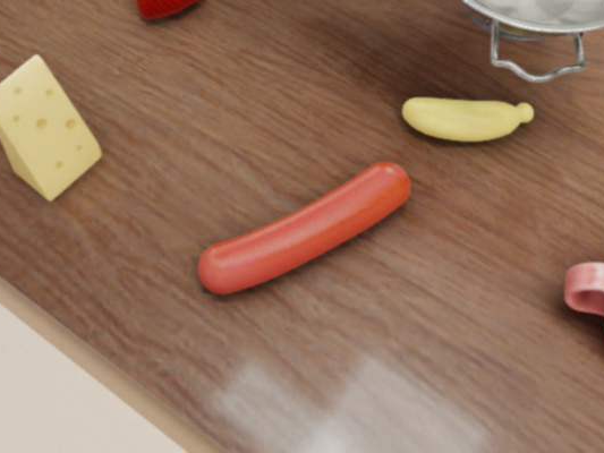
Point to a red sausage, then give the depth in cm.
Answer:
(347, 206), 30.5 cm

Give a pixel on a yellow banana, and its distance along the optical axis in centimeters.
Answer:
(432,122), 33.4 centimeters

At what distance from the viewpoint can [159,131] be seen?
0.367 meters

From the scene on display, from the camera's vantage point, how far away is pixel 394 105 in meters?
0.363

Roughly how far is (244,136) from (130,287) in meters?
0.106

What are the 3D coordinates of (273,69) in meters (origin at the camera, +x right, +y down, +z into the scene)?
(-0.017, -0.096, 0.384)

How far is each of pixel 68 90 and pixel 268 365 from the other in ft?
0.711

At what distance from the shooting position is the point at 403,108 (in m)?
0.349

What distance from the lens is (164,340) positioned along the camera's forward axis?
0.998 ft

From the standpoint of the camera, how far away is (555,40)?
0.378 meters

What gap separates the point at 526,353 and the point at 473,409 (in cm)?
3.7

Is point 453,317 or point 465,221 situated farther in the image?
point 465,221

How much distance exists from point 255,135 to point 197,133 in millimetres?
34

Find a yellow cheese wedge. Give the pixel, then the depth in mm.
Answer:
(40, 143), 332 mm

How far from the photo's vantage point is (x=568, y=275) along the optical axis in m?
0.276

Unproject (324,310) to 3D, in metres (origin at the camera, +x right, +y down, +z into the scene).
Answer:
(0.011, 0.041, 0.305)

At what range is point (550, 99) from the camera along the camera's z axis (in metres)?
0.357

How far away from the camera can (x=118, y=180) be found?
1.155 feet

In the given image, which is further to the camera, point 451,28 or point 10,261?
point 451,28

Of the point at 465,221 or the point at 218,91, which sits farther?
the point at 218,91
